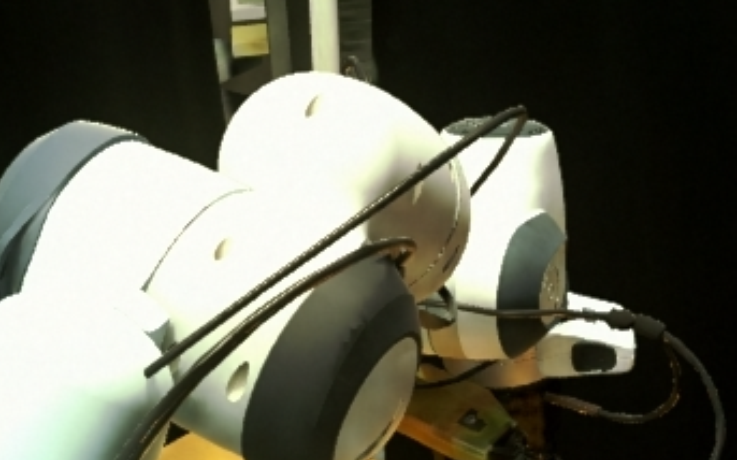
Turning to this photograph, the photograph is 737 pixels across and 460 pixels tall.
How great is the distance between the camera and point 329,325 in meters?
0.842

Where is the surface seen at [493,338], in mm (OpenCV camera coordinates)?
(77, 68, 1236)

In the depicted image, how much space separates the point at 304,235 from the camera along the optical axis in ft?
2.891

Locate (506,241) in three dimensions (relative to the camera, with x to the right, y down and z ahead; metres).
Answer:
(0.085, 0.007, 1.234)

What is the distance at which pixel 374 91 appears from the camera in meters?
0.966

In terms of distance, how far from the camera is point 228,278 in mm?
854

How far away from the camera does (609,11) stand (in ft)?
6.029

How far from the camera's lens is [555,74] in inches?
75.21

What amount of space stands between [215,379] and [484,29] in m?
1.105

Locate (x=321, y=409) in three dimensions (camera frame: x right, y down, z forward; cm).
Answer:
(-2.0, 7.6, 83.8)

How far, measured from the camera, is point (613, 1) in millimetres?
1829

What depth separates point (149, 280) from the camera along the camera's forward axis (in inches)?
33.90

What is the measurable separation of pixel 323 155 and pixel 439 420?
16.96 inches

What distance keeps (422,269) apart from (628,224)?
0.955m

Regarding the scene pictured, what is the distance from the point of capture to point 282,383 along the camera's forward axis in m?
0.838
